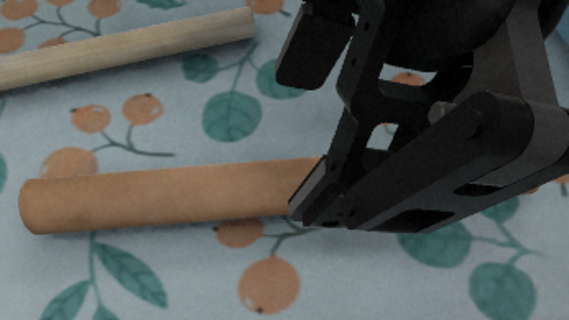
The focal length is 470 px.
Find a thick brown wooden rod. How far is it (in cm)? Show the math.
Pixel: (99, 210)
Endpoints: (169, 167), (173, 223)
Size in the image = √((173 - 169)² + (223 - 167)²) = 56 px
True size ≈ 2.6 cm
Distance = focal length × true size / size in the image = 470 × 2.6 / 56 = 21.8 cm
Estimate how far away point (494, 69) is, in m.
0.091
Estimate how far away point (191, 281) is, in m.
0.224
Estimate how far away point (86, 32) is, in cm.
28.8
